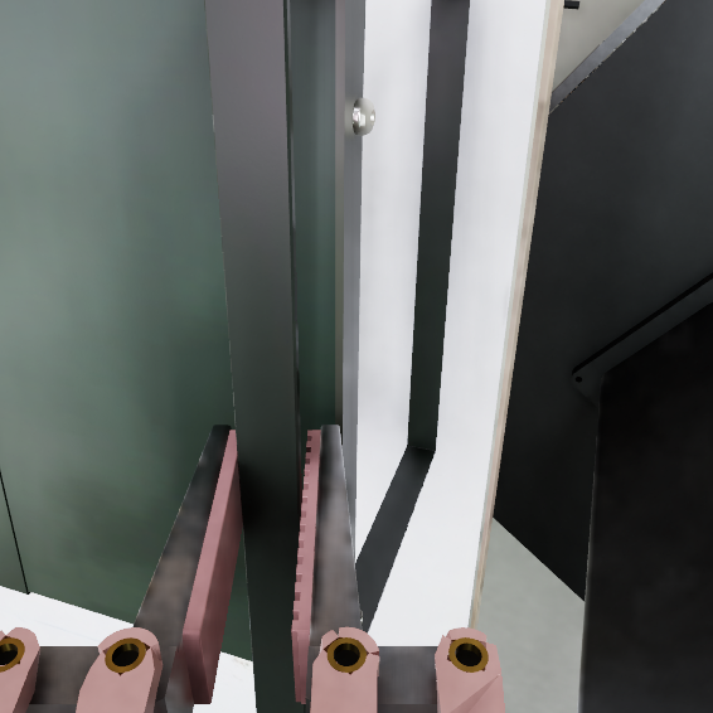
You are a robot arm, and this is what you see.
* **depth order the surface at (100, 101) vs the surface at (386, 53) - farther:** The surface at (386, 53)
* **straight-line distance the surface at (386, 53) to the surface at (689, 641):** 32 cm
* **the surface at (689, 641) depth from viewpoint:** 37 cm
